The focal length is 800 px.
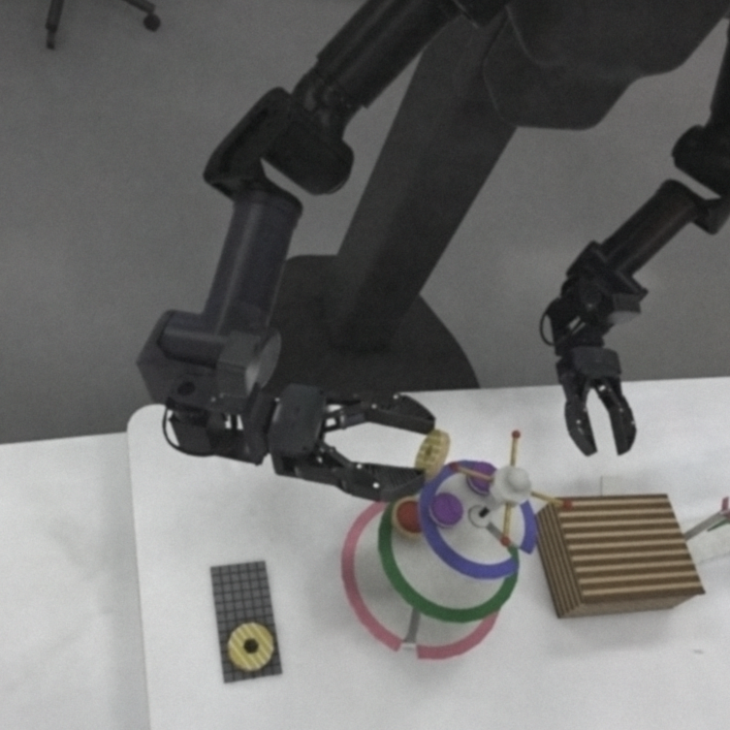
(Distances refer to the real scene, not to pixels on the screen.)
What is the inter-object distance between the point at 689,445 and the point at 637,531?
307 millimetres

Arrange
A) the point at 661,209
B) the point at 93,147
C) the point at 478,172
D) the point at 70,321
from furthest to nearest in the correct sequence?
1. the point at 93,147
2. the point at 70,321
3. the point at 478,172
4. the point at 661,209

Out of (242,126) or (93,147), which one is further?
(93,147)

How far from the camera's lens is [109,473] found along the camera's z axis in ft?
3.604

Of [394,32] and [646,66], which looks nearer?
[394,32]

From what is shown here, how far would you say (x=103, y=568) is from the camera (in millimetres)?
1026

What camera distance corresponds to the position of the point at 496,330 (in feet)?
8.032

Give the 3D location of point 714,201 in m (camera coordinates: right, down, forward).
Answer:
(0.563, -0.263, 1.280)

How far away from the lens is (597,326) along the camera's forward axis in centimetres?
122.2

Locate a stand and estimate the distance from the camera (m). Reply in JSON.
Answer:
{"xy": [516, 486], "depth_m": 0.803}

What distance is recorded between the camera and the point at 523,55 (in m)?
1.051

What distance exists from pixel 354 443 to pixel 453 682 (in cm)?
35.7

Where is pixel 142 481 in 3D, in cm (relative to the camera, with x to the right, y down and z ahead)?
(-29.7, 15.5, 106.0)

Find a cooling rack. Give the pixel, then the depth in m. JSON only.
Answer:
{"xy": [233, 585], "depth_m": 1.015}

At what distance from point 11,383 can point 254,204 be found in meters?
1.247

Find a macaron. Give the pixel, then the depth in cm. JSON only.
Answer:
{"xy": [448, 509], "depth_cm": 85.9}

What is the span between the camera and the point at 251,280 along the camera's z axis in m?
0.886

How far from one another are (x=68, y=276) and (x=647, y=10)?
163.2 centimetres

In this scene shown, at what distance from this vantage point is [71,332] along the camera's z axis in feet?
6.637

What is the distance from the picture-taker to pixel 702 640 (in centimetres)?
117.4

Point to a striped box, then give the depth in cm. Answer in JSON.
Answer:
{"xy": [643, 554], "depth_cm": 112.9}
